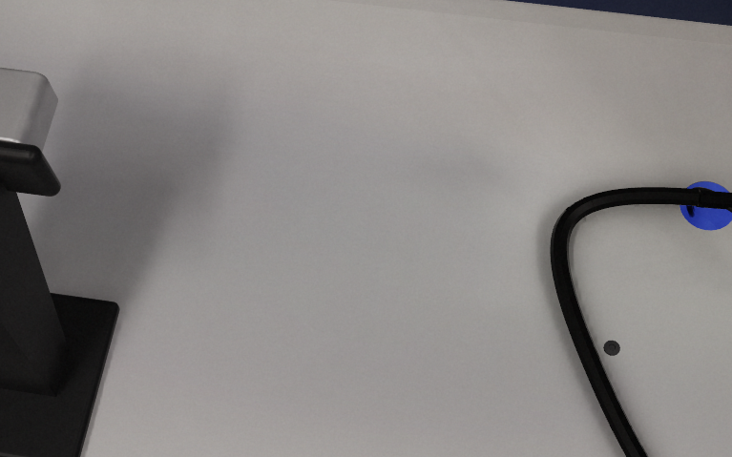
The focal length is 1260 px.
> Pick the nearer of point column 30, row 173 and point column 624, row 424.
Point column 30, row 173, by the look of it.
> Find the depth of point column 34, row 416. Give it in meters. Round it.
0.42 m, roughly.
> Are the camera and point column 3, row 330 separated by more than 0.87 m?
No.
